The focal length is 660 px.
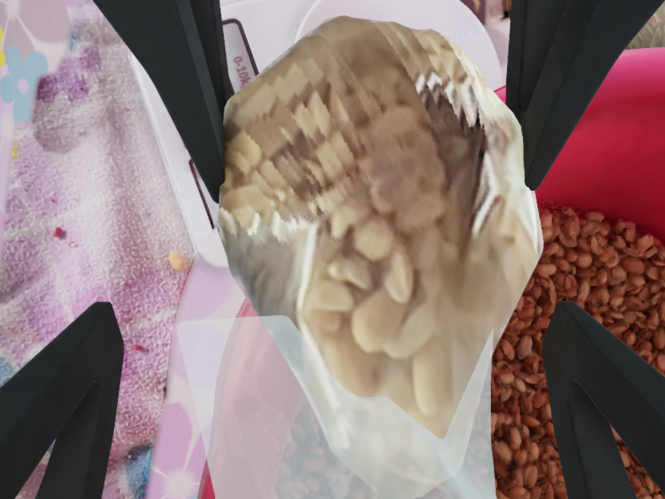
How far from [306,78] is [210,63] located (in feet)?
0.072

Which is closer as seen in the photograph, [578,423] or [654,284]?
[578,423]

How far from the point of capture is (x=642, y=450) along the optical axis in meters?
0.095

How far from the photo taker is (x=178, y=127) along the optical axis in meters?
0.115

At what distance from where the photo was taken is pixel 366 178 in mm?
121

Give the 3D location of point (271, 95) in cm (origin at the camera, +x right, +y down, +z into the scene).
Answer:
(-1.1, -2.9, 12.3)

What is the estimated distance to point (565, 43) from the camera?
0.361 ft

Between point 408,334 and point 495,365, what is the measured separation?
0.281 metres

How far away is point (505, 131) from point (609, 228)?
308 mm

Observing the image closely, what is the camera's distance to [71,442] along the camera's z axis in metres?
0.114

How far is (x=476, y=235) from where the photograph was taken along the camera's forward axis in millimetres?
128

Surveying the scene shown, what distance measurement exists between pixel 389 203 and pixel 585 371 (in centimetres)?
4.5

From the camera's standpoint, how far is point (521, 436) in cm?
37.6

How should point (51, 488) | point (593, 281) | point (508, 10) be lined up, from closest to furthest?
point (51, 488) < point (593, 281) < point (508, 10)

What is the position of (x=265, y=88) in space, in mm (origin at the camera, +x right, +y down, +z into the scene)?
(-12, -30, 123)

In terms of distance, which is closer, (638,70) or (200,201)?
(638,70)

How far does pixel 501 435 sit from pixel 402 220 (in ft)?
0.930

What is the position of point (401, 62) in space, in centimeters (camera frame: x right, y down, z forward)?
(1.3, -3.4, 12.0)

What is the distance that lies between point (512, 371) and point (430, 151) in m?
0.295

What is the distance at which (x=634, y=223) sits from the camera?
1.328 ft

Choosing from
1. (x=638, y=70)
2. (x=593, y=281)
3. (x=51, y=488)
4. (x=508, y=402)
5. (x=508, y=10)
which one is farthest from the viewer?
(x=508, y=10)

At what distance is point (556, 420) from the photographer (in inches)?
4.94

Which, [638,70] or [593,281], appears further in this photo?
[593,281]
